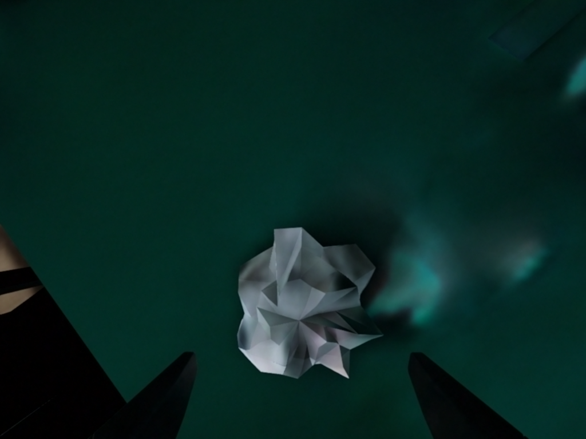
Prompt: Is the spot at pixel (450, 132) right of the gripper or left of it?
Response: right

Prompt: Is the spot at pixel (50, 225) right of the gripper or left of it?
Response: left

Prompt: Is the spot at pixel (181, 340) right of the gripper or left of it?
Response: left

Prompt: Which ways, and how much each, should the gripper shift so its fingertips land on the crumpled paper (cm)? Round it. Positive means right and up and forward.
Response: -1, 1, 2

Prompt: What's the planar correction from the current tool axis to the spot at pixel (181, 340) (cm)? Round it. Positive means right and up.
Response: -8, -4

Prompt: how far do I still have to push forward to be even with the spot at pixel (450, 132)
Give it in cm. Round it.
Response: 9

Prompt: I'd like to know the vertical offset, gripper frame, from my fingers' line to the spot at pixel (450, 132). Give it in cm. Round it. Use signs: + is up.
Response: 9

